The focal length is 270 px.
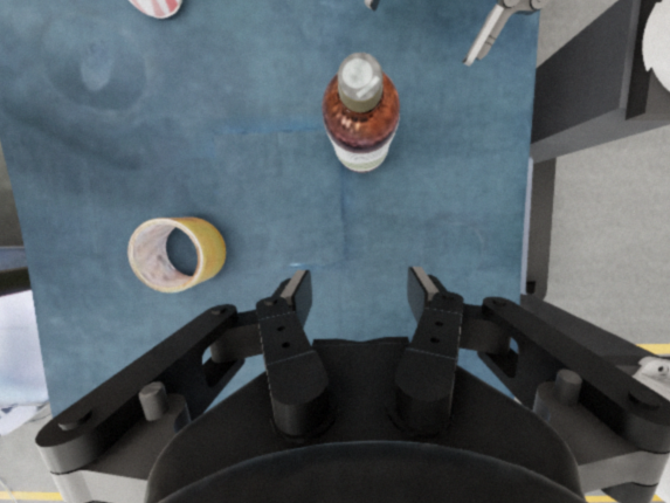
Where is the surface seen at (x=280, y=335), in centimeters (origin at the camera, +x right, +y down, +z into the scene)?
(-1.5, 2.4, 8.0)

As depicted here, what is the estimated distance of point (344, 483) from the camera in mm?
22

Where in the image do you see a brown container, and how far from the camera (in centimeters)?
(365,151), 23.2 centimeters

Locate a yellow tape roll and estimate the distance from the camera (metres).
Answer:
[154, 234], 0.371 metres

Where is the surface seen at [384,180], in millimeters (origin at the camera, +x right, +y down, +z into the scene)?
(71, -95, 354)

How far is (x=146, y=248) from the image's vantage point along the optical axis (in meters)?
0.37

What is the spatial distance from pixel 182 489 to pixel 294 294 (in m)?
0.09

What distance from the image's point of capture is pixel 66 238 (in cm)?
41.6

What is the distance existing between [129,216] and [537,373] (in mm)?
477

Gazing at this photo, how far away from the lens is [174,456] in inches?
2.15

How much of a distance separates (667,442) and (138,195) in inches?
19.36

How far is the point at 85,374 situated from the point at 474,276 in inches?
23.31

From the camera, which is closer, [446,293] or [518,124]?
[446,293]

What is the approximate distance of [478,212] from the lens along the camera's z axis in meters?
0.34

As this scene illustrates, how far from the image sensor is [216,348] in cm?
10.7

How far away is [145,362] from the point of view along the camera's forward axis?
0.270 ft

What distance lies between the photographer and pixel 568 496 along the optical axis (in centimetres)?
2.3

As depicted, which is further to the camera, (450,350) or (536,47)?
(536,47)

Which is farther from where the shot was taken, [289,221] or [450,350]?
[289,221]
